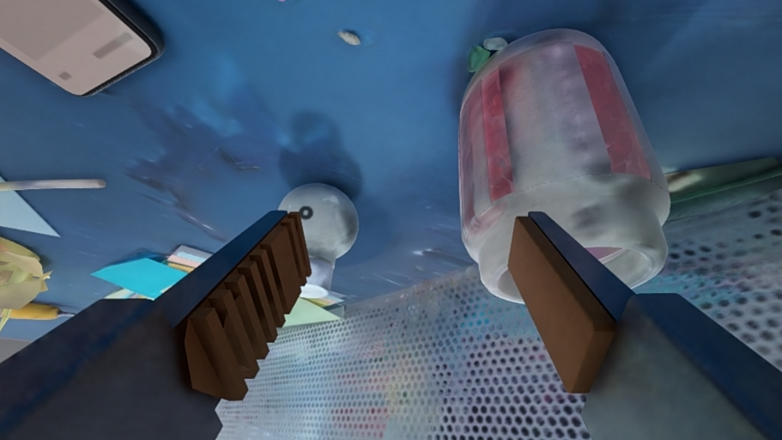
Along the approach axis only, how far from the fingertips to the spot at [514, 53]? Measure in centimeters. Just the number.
11.1
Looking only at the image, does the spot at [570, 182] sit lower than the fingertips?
No.
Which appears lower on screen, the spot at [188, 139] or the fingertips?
The fingertips.
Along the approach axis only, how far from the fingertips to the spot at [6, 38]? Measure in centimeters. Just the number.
12.4
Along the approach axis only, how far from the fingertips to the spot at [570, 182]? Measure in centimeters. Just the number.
4.2
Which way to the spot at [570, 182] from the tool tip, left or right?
right
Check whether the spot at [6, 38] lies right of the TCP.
No.
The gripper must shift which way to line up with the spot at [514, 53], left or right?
right
